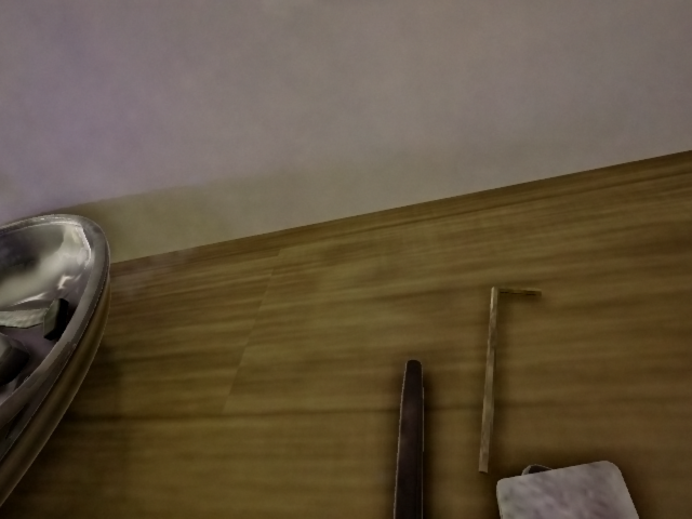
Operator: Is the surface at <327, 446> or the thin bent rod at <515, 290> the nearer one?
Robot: The surface at <327, 446>
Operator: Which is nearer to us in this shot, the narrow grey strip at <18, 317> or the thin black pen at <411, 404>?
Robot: The thin black pen
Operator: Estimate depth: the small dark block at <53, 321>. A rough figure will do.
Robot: 18 centimeters
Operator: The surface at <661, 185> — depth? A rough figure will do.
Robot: 15 centimeters
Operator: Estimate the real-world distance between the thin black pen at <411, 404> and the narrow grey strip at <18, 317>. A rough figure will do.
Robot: 25 centimeters
